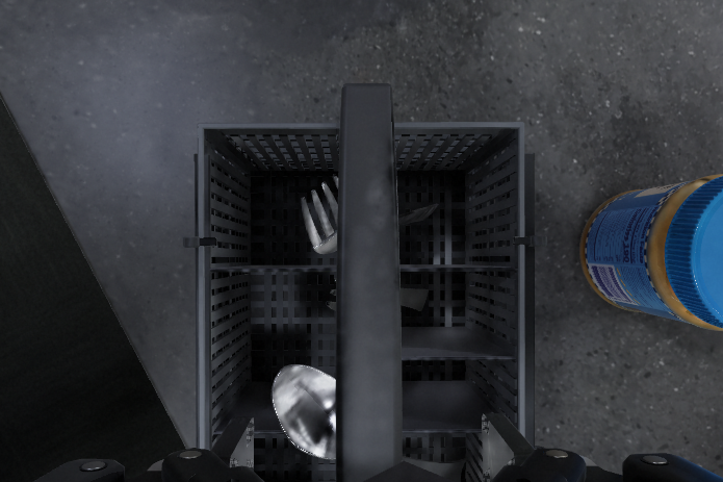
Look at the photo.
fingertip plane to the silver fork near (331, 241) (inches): 2.9
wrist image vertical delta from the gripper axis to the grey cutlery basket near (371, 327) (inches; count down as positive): -1.3
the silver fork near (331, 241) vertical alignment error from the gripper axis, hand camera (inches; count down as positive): -2.4
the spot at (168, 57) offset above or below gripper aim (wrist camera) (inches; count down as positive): -7.0
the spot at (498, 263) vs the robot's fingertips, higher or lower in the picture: higher
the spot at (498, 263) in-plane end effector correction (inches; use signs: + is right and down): (+2.7, -2.0)
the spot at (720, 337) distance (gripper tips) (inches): 12.6
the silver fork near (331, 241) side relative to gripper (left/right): left
